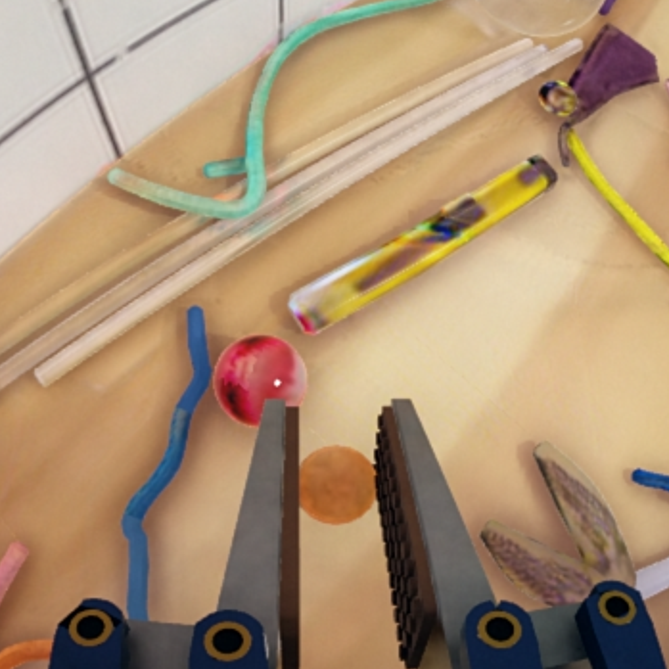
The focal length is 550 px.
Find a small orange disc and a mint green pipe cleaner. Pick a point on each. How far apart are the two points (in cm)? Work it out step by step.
Small orange disc: pixel (324, 478), depth ≈ 11.8 cm
Mint green pipe cleaner: pixel (129, 179), depth ≈ 19.9 cm
Difference across the image ≈ 11.3 cm
Depth difference = 19.9 − 11.8 = 8.1 cm
Straight-line distance = √(difference across the image² + depth difference²) = √(11.3² + 8.1²) = 13.9 cm
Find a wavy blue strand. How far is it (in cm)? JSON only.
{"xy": [662, 484], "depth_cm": 16.2}
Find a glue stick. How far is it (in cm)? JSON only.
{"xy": [163, 238], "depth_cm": 19.6}
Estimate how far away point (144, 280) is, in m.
0.19
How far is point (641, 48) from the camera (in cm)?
25.8
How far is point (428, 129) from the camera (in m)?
0.22
